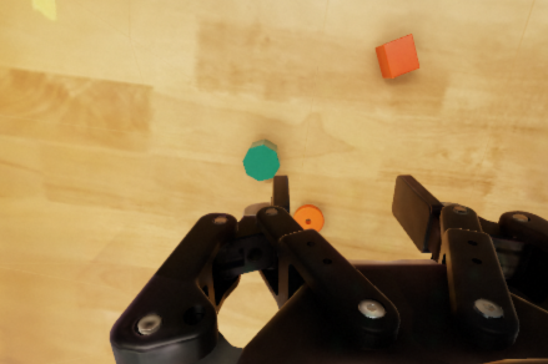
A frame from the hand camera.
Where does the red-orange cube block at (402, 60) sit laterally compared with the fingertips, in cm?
right 8.9 cm
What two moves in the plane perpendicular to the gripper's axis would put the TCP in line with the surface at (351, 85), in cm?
right 5.0 cm, up 2.7 cm
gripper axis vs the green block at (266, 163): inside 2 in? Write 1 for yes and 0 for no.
0
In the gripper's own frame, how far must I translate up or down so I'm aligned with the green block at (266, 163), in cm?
down 4.7 cm
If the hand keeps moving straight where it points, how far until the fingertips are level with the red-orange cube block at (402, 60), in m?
about 0.179 m
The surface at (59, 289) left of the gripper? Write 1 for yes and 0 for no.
1
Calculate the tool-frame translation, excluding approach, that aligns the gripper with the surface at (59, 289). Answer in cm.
left 32.5 cm, down 23.8 cm
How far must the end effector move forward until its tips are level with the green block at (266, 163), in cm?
about 16.8 cm
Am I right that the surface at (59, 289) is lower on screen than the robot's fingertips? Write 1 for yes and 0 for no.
1
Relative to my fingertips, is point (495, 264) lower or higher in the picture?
lower
